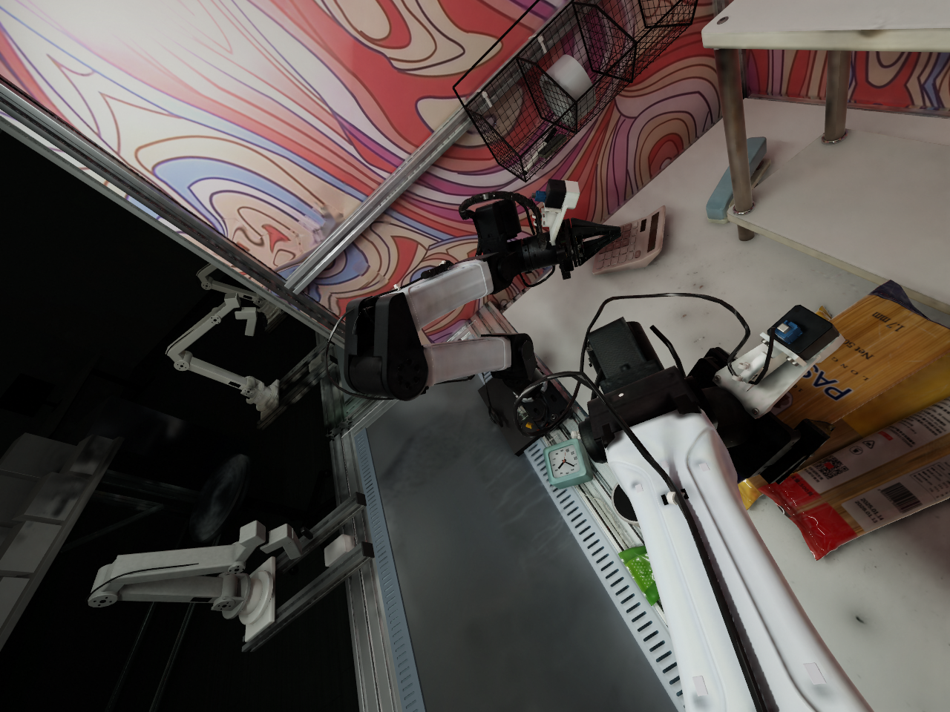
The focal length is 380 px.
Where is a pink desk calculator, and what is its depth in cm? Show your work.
Pixel: (621, 251)
Endpoints: (593, 264), (663, 232)
Apparent size = √((663 − 593)² + (264 − 232)²) = 77 px
Real size ≈ 14.6 cm
Distance from the camera = focal length × real size / apparent size = 380 × 14.6 / 77 = 72.1 cm
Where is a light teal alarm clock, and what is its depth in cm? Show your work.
Pixel: (575, 460)
Endpoints: (560, 442), (573, 485)
Apparent size = √((573 − 560)² + (485 − 442)²) = 45 px
Real size ≈ 6.9 cm
Distance from the camera = focal length × real size / apparent size = 380 × 6.9 / 45 = 58.3 cm
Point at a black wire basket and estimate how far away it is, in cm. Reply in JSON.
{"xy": [625, 33], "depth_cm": 56.8}
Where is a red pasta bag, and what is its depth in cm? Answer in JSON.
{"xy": [873, 482], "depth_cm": 40.6}
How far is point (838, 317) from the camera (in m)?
0.395
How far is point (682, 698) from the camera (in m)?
0.426
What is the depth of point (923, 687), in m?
0.343
